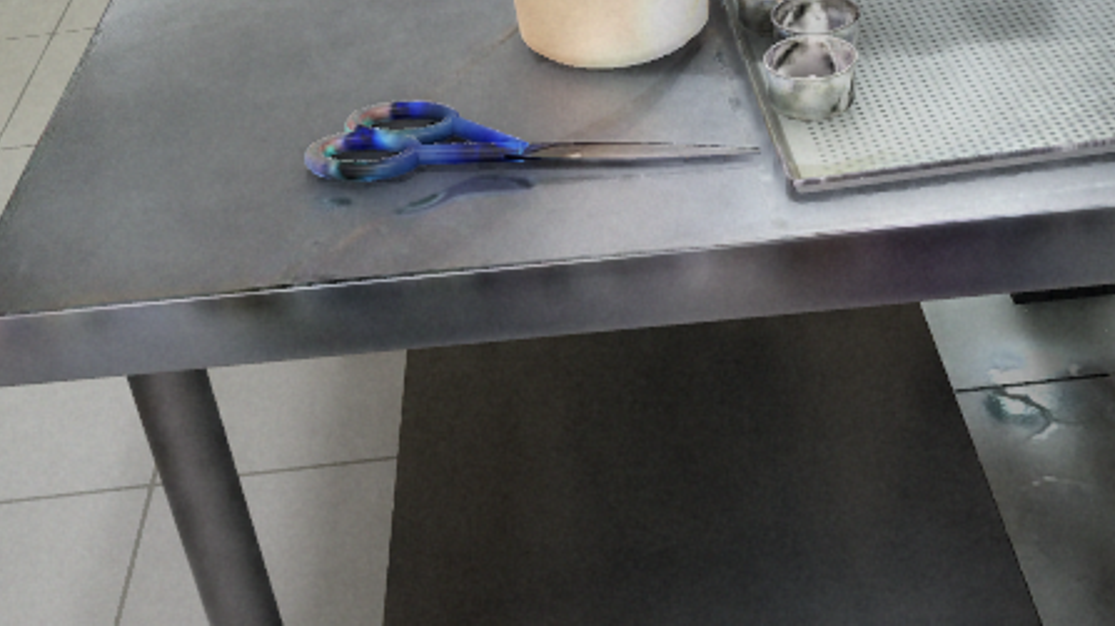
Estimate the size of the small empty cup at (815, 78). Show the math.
Physical size: about 3.9 cm
Opposite edges: (768, 78), (855, 78)
Apparent size = 855 - 768 = 87 px
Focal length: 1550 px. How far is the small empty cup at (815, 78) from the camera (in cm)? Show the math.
Distance from the camera = focal length * physical size / apparent size = 1550 * 3.9 / 87 = 69.5 cm
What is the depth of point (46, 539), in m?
1.872
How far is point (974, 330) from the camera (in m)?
1.959
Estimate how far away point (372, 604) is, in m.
1.709
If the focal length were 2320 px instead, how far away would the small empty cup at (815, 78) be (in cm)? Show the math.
Distance from the camera = focal length * physical size / apparent size = 2320 * 3.9 / 87 = 104.0 cm
